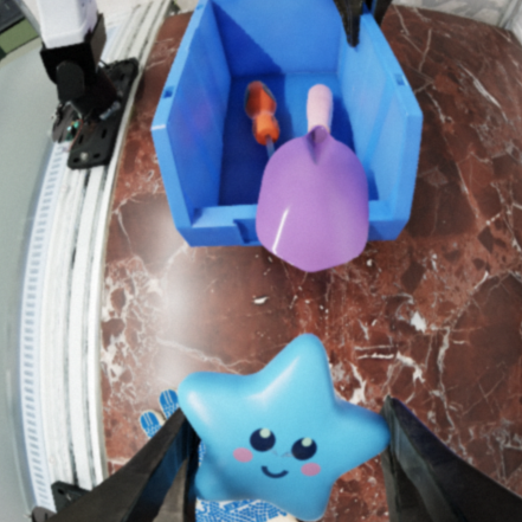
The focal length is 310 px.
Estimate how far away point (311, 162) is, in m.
0.185
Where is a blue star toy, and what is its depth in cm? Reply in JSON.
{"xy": [277, 445], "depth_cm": 7.4}
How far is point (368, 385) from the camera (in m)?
0.270
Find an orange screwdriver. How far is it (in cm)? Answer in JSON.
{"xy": [269, 133], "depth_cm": 23.5}
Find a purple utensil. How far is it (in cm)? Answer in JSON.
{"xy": [298, 185], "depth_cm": 18.1}
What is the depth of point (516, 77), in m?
0.352
